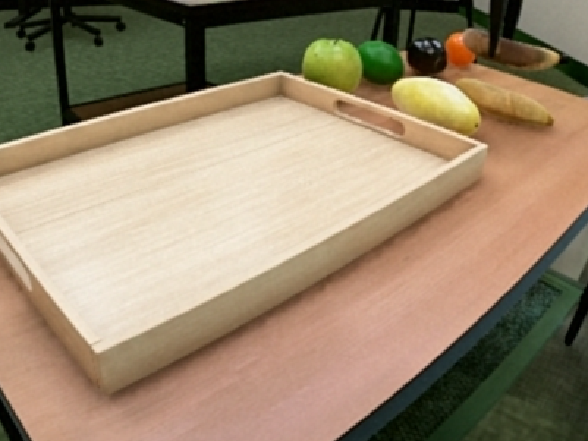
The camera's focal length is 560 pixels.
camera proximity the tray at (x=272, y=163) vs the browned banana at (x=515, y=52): the tray
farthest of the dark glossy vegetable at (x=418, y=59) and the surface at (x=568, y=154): the dark glossy vegetable at (x=418, y=59)
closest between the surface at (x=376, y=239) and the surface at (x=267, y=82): the surface at (x=376, y=239)
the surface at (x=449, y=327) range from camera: 0.367 m
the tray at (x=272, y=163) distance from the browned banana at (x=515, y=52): 0.357 m
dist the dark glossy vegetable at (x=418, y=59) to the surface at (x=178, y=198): 0.520 m
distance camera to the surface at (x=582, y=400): 0.883 m
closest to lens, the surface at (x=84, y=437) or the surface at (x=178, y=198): the surface at (x=84, y=437)
